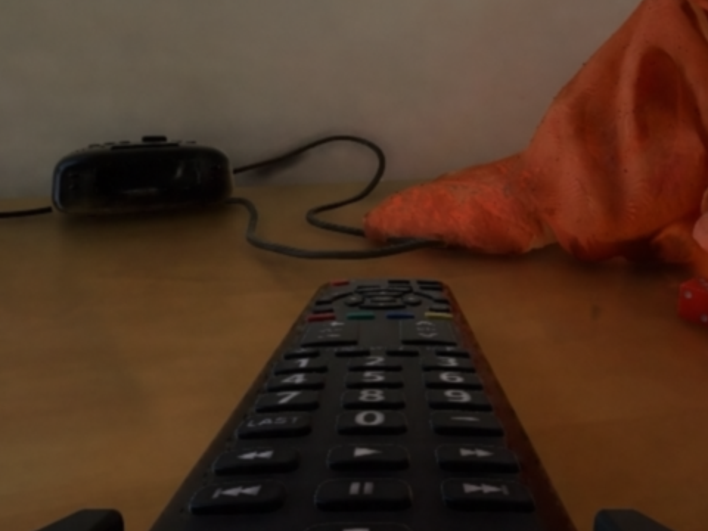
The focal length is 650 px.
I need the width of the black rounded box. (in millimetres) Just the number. 45
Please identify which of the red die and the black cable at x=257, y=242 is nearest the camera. red die
